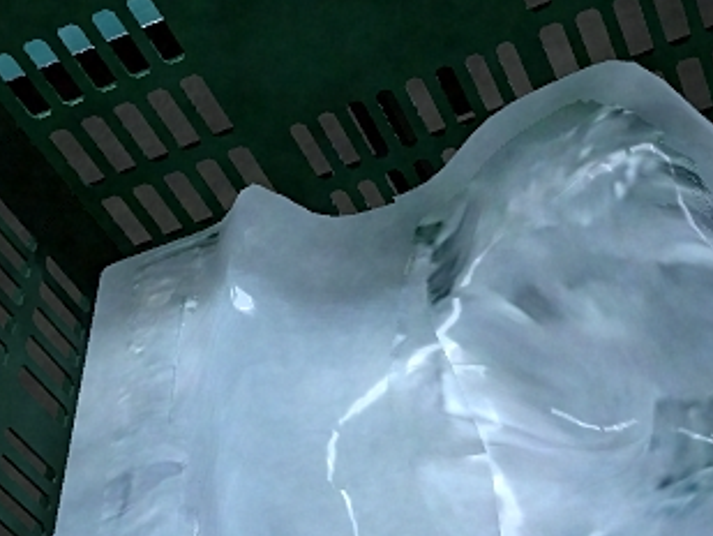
Measured from the camera, the translucent plastic bags at pixel (681, 271) is 57.9 cm away.
The point at (686, 514) is at a depth of 53.3 cm.
Checking the point at (42, 225) against the point at (591, 518), the farther from the camera turns out to be the point at (42, 225).
The distance between the lens and the point at (361, 118) is 121.3 cm.
The actual distance between the translucent plastic bags at pixel (681, 271) and the point at (222, 165) is close to 28.3 cm.
Between the point at (222, 165) and the point at (661, 507), the one lying at greater depth is the point at (222, 165).
From the viewpoint of this photo, the point at (543, 400) is 62.8 cm away.
The vector from the point at (661, 507) to the point at (543, 400) has a length of 9.7 cm.
